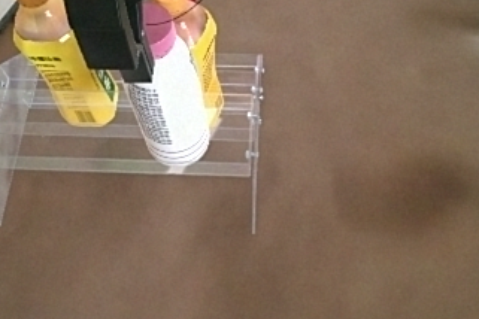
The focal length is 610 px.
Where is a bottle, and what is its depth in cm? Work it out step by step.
Location: (161, 125)
Endpoints: (136, 118), (201, 92)
Span in pixels = sqrt((201 - 136)**2 + (118 - 92)**2) = 70 px
Actual span ~ 5.9 cm
Depth = focal length * actual span / span in pixels = 610 * 5.9 / 70 = 51.4 cm
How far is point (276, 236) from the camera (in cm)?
71.7
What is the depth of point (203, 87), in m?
0.607
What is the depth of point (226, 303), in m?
0.683
